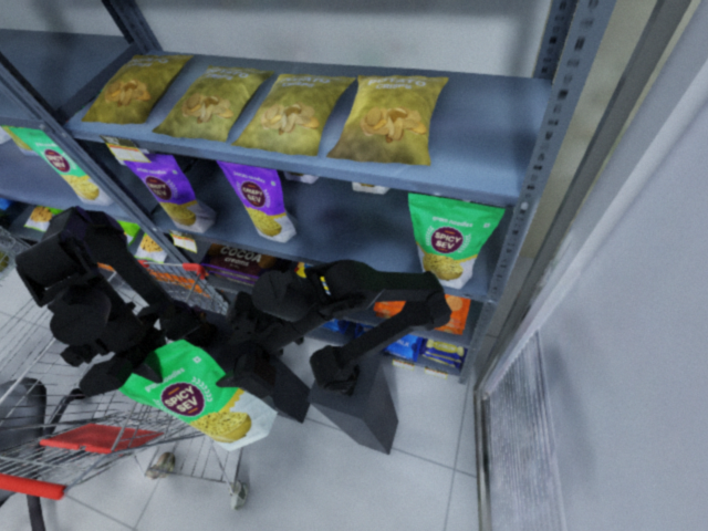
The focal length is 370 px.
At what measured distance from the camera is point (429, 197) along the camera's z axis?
77.4 cm

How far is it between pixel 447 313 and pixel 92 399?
2001 mm

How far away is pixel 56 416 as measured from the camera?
1.768 m

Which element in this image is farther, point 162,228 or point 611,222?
point 162,228

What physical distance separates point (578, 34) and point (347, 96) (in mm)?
551

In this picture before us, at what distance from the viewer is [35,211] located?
1841 millimetres

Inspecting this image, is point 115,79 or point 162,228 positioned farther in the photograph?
point 162,228

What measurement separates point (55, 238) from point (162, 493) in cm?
155.0

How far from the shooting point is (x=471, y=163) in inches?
27.10

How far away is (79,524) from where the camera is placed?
1.610m

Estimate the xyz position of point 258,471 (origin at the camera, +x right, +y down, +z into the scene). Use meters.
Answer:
(-0.404, 0.884, 1.602)

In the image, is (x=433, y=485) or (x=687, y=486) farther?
(x=433, y=485)

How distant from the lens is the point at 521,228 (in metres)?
0.685

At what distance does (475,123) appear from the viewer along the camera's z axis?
747 millimetres

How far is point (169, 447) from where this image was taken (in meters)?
1.718

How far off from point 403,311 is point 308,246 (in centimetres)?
46.8

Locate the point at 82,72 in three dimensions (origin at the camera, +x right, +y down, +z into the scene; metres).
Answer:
(-0.739, -0.529, 1.046)
